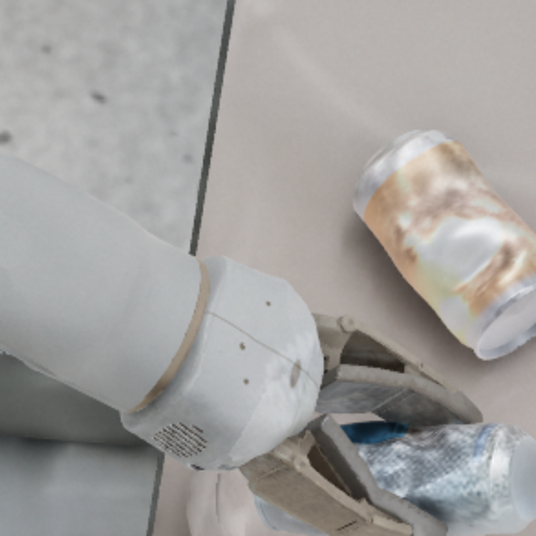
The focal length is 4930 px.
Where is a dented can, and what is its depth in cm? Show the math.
Position in the image: (410, 202)
Edges: (409, 283), (504, 203)
Size in the image = √((504 − 409)² + (283 − 203)²) = 124 px
Physical size ≈ 6.1 cm
Distance from the camera = focal length × physical size / size in the image = 4930 × 6.1 / 124 = 242.5 cm
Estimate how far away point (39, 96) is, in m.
3.52
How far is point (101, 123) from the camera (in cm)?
350.7
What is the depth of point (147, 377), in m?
2.24
